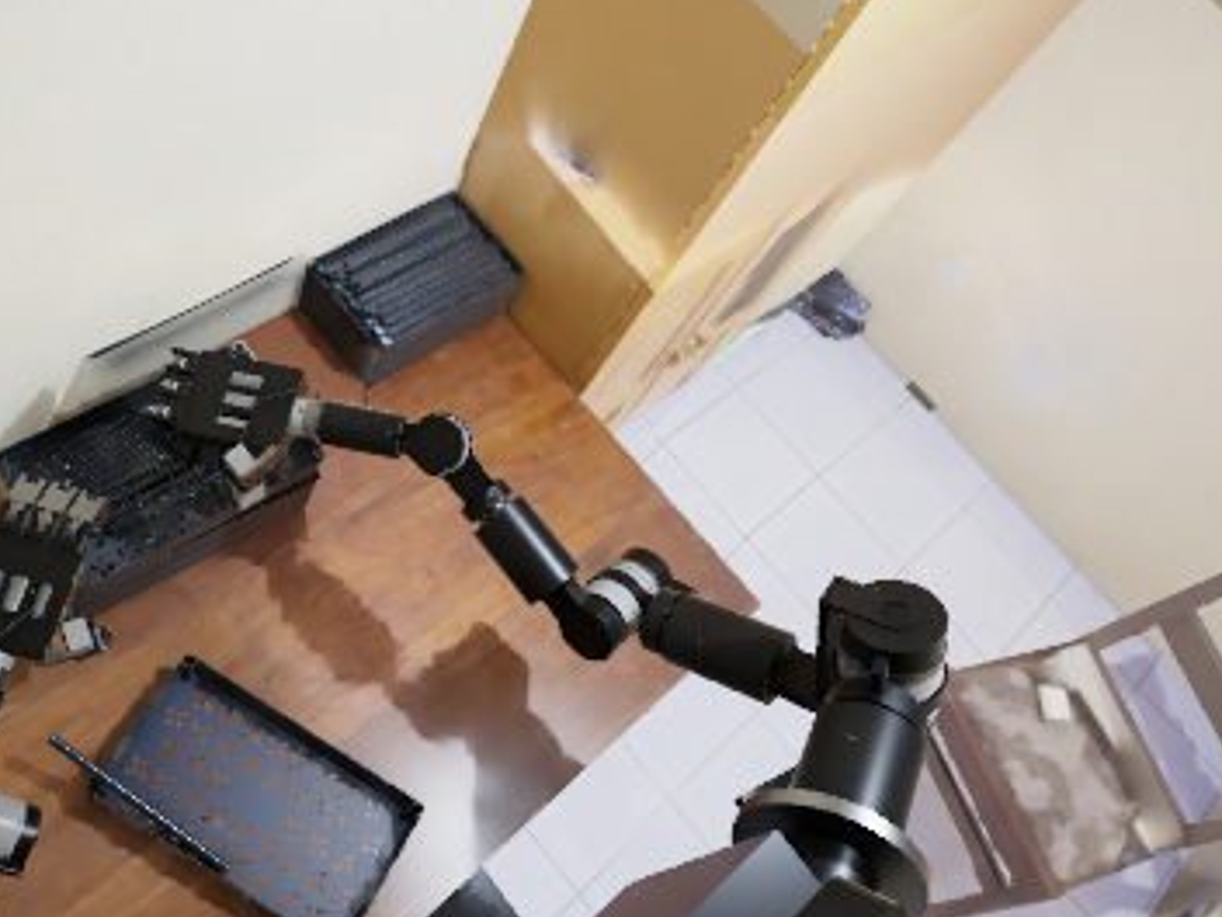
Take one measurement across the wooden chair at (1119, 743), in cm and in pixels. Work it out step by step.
Physical size ≈ 42.5 cm
Edges: (1087, 632), (1152, 857)
Apparent size = √((1152 − 1087)² + (857 − 632)²) = 234 px
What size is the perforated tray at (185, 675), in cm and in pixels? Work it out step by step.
Physical size ≈ 35.7 cm
Edges: (135, 722), (382, 882)
Apparent size = √((382 − 135)² + (882 − 722)²) = 294 px
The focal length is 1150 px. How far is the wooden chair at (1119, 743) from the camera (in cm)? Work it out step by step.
Depth = focal length × physical size ÷ apparent size = 1150 × 42.5 ÷ 234 = 208.9 cm
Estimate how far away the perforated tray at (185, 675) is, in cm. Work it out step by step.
Depth = focal length × physical size ÷ apparent size = 1150 × 35.7 ÷ 294 = 139.6 cm
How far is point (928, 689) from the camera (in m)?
1.083
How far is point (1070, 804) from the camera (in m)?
2.094
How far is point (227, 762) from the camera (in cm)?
141.3
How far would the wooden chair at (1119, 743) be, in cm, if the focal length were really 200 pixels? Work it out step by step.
Depth = focal length × physical size ÷ apparent size = 200 × 42.5 ÷ 234 = 36.3 cm
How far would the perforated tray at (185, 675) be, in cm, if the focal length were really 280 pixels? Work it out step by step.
Depth = focal length × physical size ÷ apparent size = 280 × 35.7 ÷ 294 = 34.0 cm
